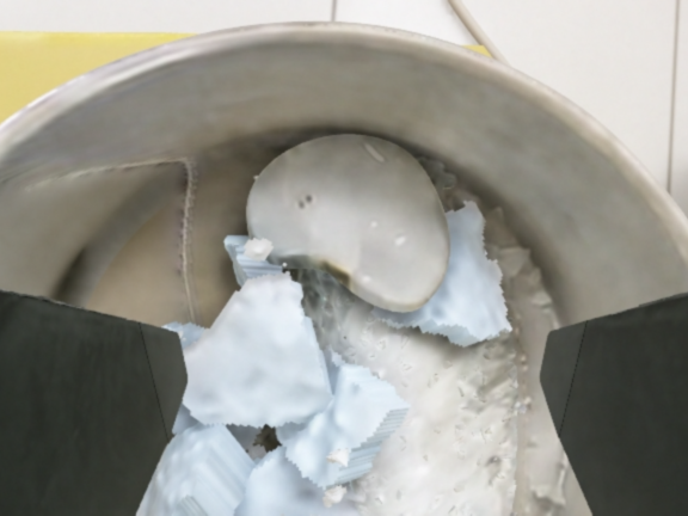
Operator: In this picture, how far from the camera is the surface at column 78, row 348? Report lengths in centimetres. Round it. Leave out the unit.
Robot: 7
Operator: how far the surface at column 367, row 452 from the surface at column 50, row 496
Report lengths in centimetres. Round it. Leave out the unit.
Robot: 11
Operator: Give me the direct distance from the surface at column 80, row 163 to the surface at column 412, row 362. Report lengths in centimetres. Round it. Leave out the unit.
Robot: 11
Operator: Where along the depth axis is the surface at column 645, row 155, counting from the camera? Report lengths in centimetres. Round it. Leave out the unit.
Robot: 51
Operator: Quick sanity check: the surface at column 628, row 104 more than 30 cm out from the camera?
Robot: yep
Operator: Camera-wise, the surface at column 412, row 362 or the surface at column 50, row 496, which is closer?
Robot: surface at column 50, row 496
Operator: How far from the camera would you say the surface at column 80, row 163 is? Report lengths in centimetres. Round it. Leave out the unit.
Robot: 15
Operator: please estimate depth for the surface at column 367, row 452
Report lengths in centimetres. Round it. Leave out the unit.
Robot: 17
